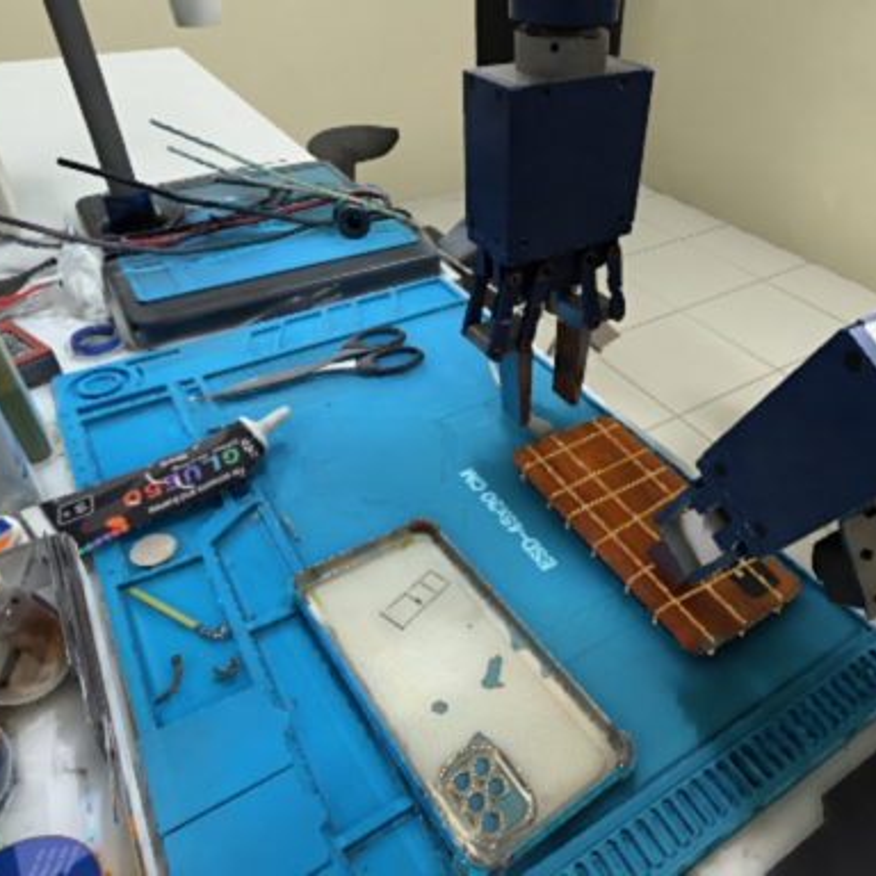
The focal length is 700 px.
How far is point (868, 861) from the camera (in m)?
0.262
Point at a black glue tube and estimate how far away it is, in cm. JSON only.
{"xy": [119, 514], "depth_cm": 38.0}
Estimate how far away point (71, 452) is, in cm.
43.0
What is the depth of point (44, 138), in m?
0.937
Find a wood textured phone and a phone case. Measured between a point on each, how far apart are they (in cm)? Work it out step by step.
Wood textured phone: pixel (646, 493), depth ≈ 39.8 cm
Phone case: pixel (509, 779), depth ≈ 28.1 cm
Offset in the image plane ≈ 13.0 cm
Depth offset = 39.8 - 28.1 = 11.7 cm
Distance = sqrt(offset in the image plane^2 + depth offset^2) = sqrt(13.0^2 + 11.7^2) = 17.5 cm
